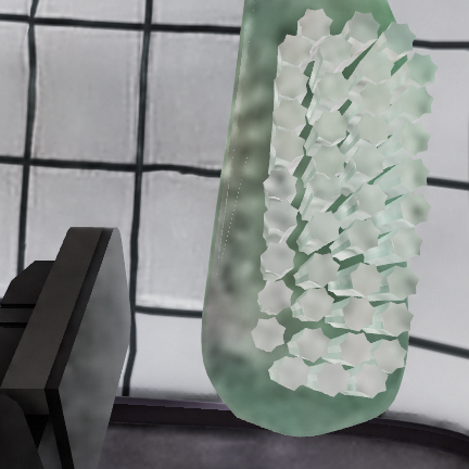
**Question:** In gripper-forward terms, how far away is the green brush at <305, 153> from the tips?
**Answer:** 1.8 cm.

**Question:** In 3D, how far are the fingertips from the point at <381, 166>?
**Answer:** 1.9 cm.

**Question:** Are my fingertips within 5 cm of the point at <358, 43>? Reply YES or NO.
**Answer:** YES.

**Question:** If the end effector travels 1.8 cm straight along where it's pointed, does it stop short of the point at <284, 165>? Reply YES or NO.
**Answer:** NO.

